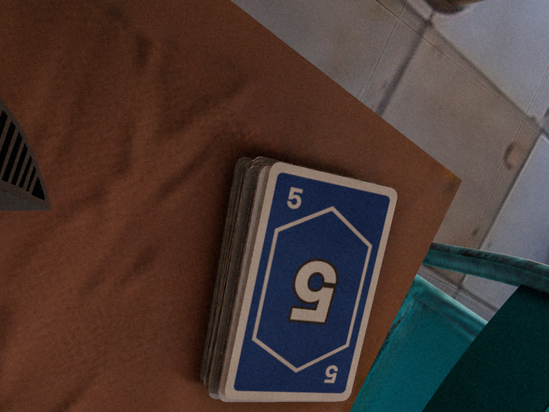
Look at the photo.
### How far must you still advance to be level with the blue card at <319, 359>?
0.115 metres

### What lateral and vertical jog brings the TCP onto the line toward the blue card at <319, 359>?
0.051 metres to the right, 0.003 metres down

### In order to align with point <167, 23>, should the arm translate left or right?
Right

### Say how far the tool tip is from point <113, 44>.
0.111 metres

### From the fingertips, how far forward (along the gripper axis) is point <167, 23>?
0.066 metres

